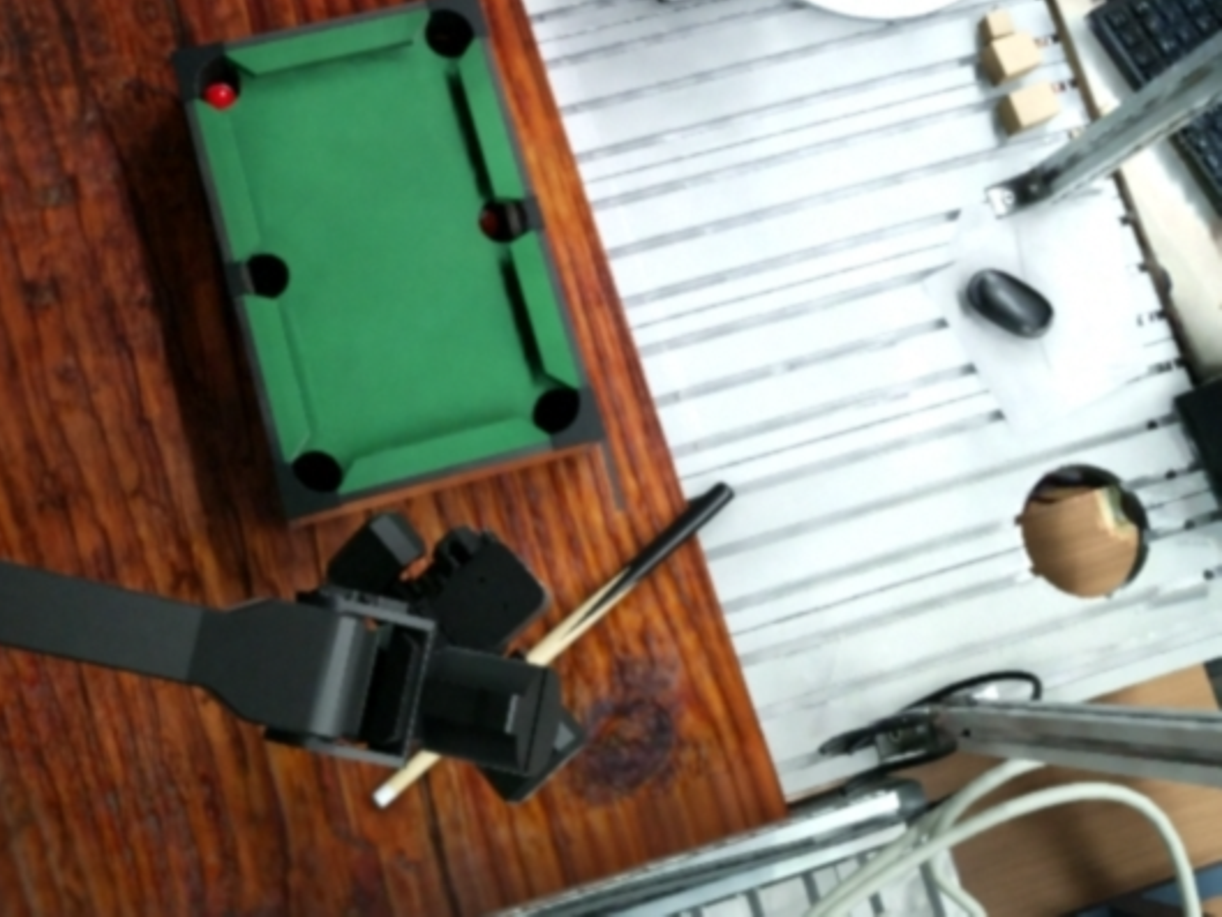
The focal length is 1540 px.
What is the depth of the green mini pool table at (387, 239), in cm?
112.8
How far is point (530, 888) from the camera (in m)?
1.072
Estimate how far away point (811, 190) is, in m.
1.206
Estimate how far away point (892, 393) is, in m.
1.189
